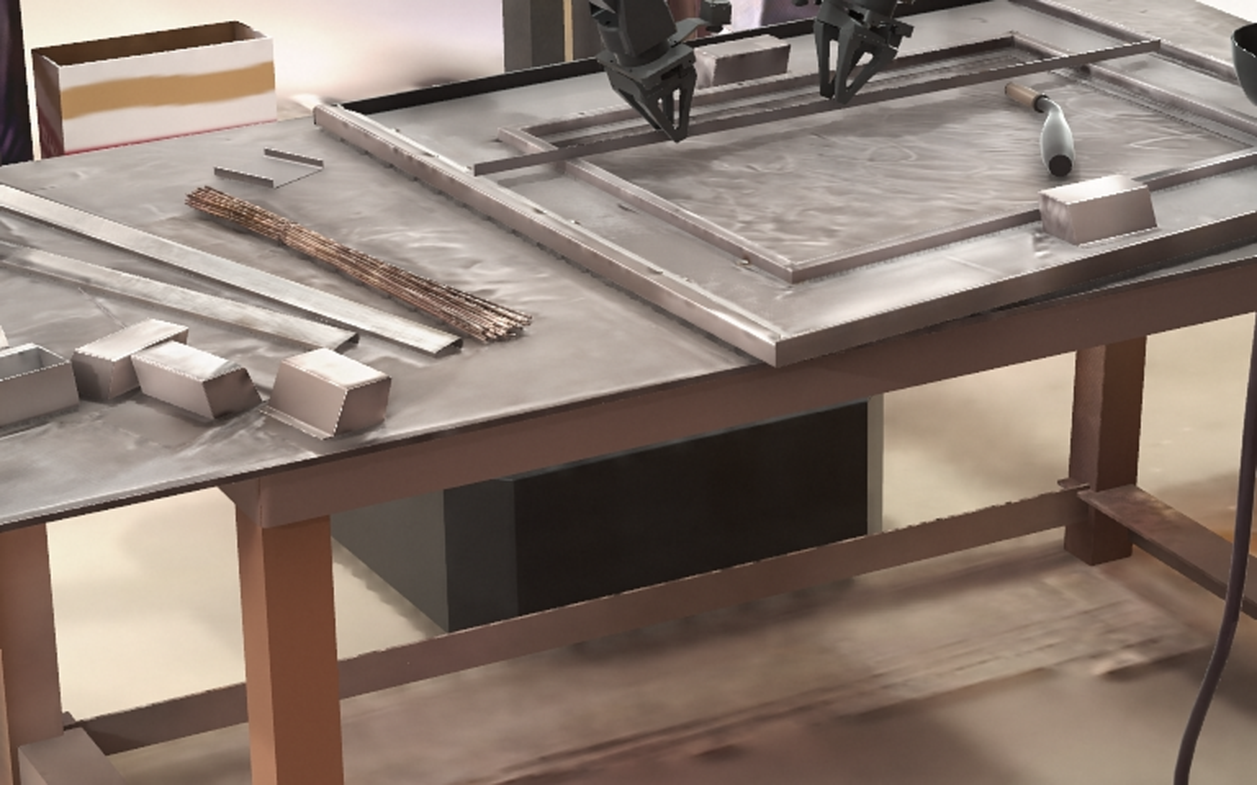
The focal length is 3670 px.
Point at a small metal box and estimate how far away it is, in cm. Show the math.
Pixel: (210, 380)
Opposite edges: (131, 356), (258, 403)
Apparent span = sqrt((258 - 131)**2 + (403 - 356)**2) = 135 px
True span ~ 11.9 cm
Depth = focal length * true span / apparent span = 3670 * 11.9 / 135 = 323.5 cm
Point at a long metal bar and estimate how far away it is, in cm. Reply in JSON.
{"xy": [17, 205], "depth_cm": 367.5}
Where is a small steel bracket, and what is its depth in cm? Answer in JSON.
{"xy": [270, 175], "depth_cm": 376.8}
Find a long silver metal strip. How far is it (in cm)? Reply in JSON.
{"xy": [717, 125], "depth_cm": 381.2}
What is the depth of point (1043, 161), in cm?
372.1
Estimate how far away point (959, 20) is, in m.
4.267
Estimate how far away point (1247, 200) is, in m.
3.616
